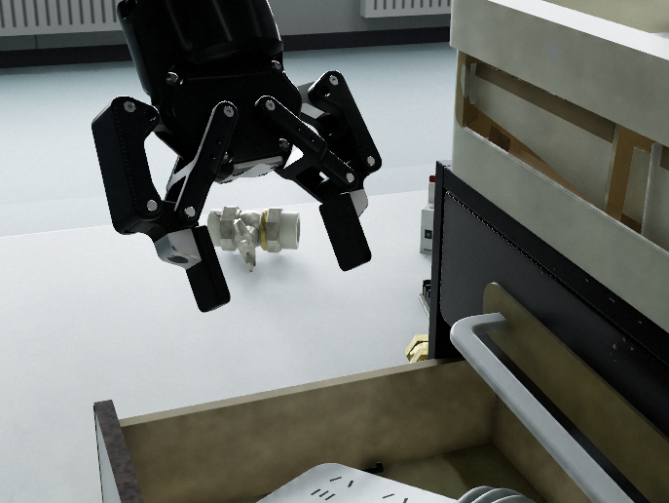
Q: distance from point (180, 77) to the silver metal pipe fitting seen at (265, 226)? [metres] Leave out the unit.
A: 0.469
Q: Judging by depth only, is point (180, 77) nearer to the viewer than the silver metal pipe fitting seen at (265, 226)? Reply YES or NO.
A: YES
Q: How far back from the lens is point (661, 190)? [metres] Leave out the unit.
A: 0.381
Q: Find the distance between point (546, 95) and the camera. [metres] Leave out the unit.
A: 0.457
